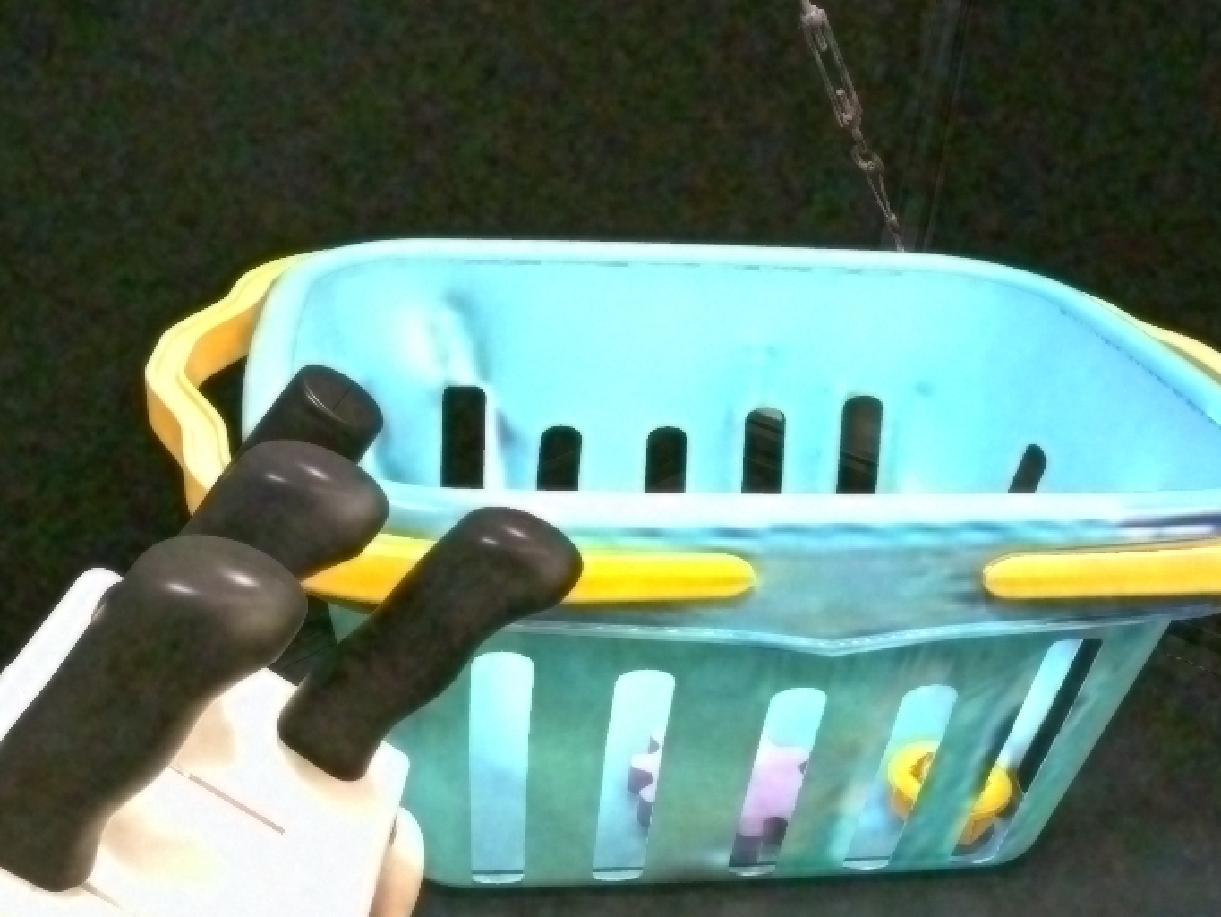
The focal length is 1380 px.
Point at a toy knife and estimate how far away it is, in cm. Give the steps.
Location: (464, 590)
Edges: (386, 596), (458, 675)
Span in the image = sqrt((458 - 386)^2 + (675 - 596)^2) = 107 px
Actual span: about 1.6 cm
Depth = focal length * actual span / span in the image = 1380 * 1.6 / 107 = 20.6 cm
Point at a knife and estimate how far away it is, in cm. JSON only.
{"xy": [104, 728], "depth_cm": 15.3}
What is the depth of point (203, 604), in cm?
14.4
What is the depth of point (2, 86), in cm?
32.9
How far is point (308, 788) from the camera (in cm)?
21.4
